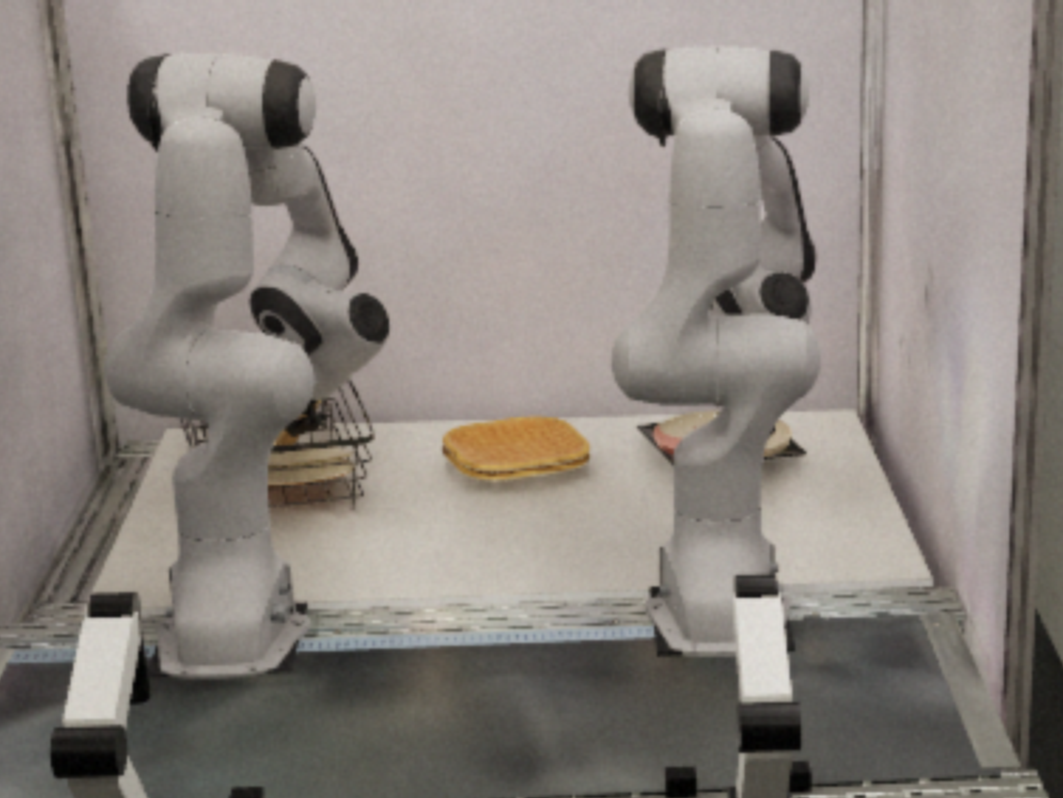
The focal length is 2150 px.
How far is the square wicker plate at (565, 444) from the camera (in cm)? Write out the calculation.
Actual size ≈ 20.5 cm
Edges: (451, 453), (582, 434)
Size in pixels = √((582 − 451)² + (453 − 434)²) = 132 px
Distance = focal length × actual size / size in pixels = 2150 × 20.5 / 132 = 333.9 cm
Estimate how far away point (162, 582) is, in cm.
283.9
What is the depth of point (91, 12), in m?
3.162
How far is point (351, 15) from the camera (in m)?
3.207
